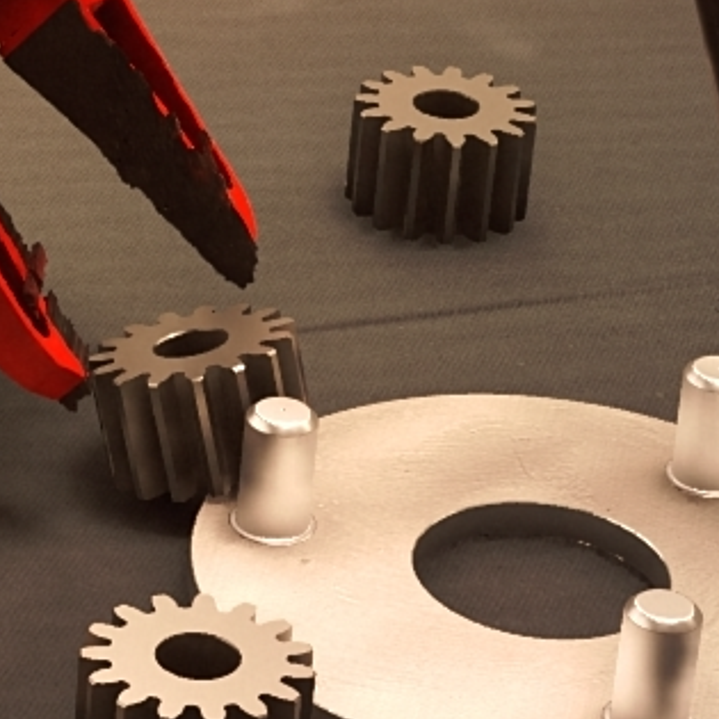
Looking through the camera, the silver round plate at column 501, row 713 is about 74.6 cm away.
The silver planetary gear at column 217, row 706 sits 70.8 cm from the camera.
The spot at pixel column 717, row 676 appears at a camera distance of 76.4 cm.
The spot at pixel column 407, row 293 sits 90.5 cm from the camera.
